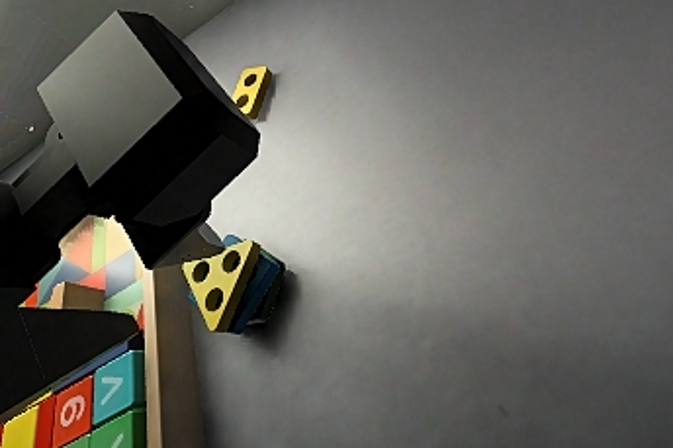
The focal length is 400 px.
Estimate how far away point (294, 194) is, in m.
0.263
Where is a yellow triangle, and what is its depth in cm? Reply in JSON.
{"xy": [218, 319], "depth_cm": 21.3}
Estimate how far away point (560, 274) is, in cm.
17.8
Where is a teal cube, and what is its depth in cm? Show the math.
Pixel: (116, 396)
Endpoints: (120, 356), (120, 416)
Span in pixels = 416 - 356 = 60 px
Physical span ≈ 3.0 cm
Depth = focal length * physical span / span in pixels = 400 * 3.0 / 60 = 20.0 cm
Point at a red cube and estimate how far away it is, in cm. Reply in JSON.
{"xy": [73, 423], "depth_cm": 21.5}
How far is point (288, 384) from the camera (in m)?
0.211
